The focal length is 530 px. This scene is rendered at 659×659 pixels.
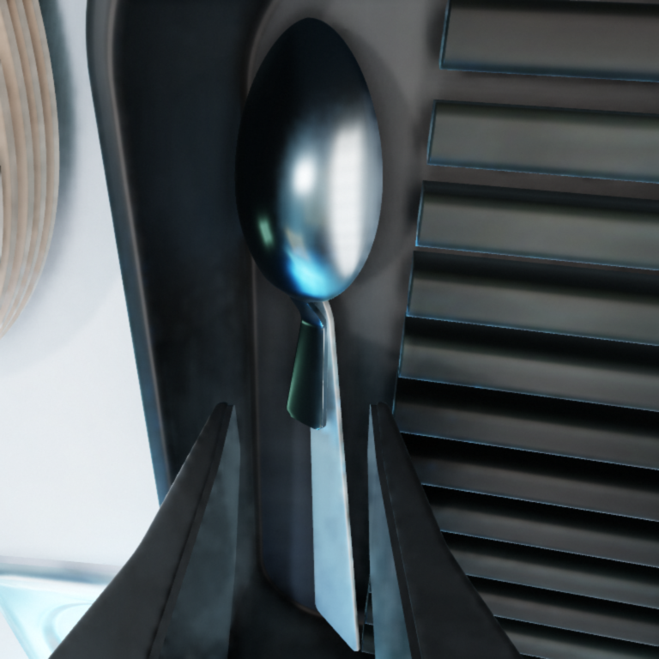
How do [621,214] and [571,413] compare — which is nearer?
[621,214]

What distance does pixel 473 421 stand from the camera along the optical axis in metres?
0.109

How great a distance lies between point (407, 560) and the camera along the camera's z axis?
62 millimetres

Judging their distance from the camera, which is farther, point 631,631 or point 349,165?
point 631,631

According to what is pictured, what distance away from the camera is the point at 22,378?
0.553 feet

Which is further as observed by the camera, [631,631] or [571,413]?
[631,631]

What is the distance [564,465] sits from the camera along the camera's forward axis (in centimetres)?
11.5

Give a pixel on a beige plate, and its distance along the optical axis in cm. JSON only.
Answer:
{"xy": [24, 141], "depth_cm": 10.0}

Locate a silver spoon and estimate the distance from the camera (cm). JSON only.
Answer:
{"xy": [293, 99], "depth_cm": 8.4}

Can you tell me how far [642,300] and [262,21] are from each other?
82mm

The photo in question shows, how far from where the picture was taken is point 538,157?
0.082 meters

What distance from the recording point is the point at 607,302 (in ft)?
0.302

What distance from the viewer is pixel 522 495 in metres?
0.116

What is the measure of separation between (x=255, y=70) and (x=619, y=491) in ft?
0.366

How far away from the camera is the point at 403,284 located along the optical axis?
11.2 cm

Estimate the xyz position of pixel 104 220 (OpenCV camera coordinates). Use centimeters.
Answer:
(-5.7, -2.8, 13.4)

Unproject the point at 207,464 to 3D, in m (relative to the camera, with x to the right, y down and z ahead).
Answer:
(-0.017, 0.019, 0.075)

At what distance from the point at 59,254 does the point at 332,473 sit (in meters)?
0.093
